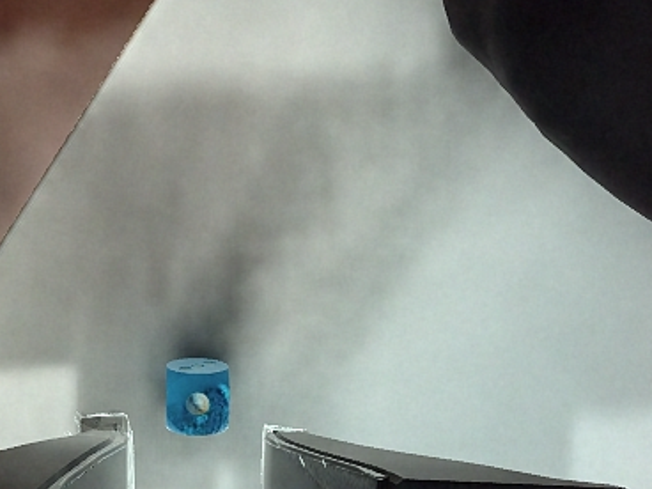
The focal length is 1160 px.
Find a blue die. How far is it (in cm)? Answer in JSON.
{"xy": [197, 388], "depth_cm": 22.7}
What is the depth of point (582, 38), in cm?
13.5
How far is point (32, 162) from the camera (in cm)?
98.4
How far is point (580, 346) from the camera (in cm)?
23.8
